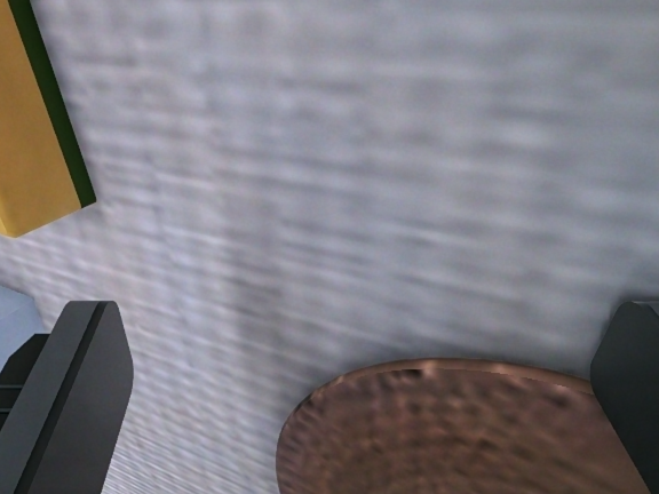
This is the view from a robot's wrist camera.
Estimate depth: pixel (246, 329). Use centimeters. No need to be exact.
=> 15 centimeters
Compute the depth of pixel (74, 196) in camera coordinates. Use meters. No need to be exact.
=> 0.14 meters
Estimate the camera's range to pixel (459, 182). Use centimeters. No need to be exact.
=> 10 centimeters
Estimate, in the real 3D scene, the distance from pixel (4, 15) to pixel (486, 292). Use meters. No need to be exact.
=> 0.12 meters
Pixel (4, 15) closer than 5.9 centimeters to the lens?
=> No
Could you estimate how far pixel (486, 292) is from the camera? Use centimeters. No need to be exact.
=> 11 centimeters
